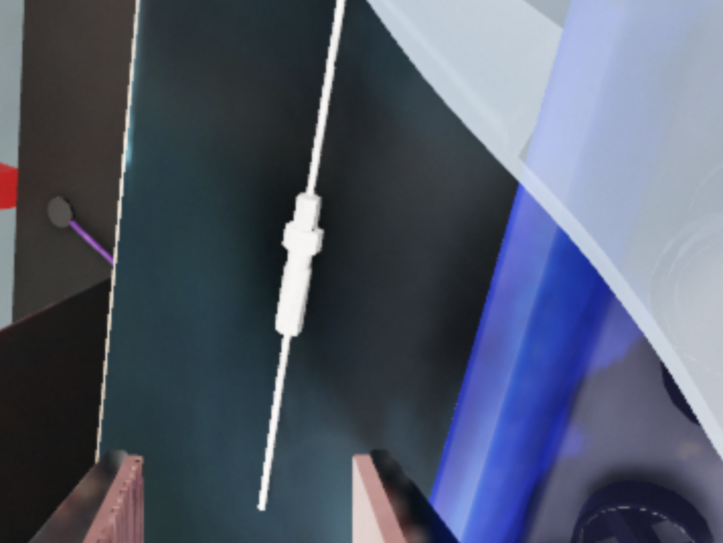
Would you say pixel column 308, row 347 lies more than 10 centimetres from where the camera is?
Yes
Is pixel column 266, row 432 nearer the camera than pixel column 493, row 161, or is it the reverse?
Pixel column 493, row 161
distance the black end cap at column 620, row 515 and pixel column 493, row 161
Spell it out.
Seven centimetres
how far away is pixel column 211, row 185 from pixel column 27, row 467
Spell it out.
Twenty-two centimetres
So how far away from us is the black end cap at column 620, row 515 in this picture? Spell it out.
Eighteen centimetres
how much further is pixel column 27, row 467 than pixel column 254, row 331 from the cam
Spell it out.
Fifteen centimetres
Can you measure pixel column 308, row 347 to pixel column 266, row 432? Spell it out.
Three centimetres
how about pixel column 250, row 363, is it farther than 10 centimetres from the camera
Yes
